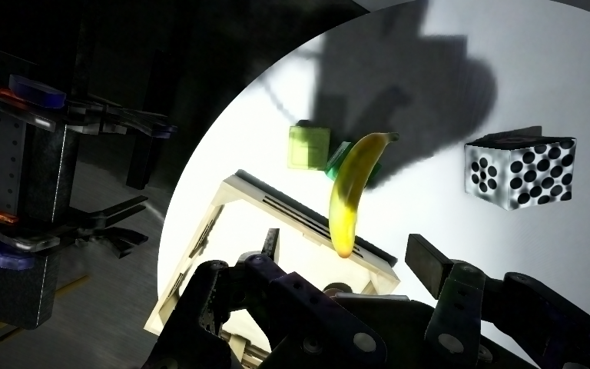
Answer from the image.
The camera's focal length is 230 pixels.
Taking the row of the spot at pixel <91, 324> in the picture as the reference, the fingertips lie above it.
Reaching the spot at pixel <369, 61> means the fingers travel 0.07 metres right, 0.17 metres up and 0.20 metres forward.
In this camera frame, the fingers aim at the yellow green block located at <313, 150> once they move up.
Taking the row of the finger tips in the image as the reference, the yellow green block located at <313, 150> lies above it.
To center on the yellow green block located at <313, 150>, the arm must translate left.
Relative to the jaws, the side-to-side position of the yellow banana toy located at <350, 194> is 0.03 metres right.
